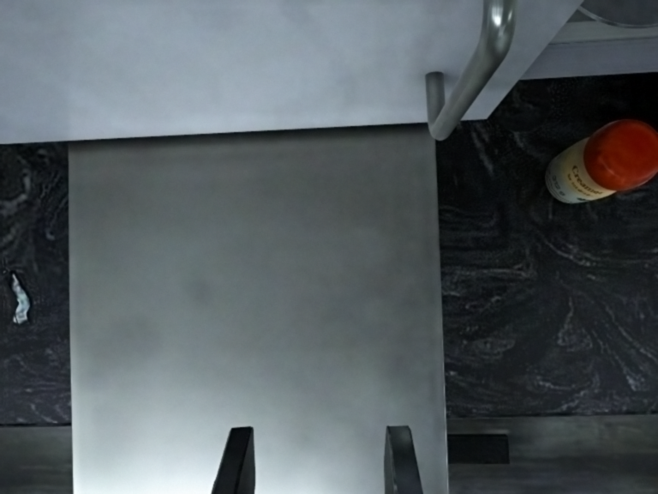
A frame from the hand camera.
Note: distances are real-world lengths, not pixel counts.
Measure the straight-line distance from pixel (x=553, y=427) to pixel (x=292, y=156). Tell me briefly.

Best guess: 1.545m.

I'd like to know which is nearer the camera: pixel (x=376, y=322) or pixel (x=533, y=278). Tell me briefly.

Closer: pixel (x=376, y=322)

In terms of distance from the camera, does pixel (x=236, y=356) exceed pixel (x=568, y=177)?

Nope.

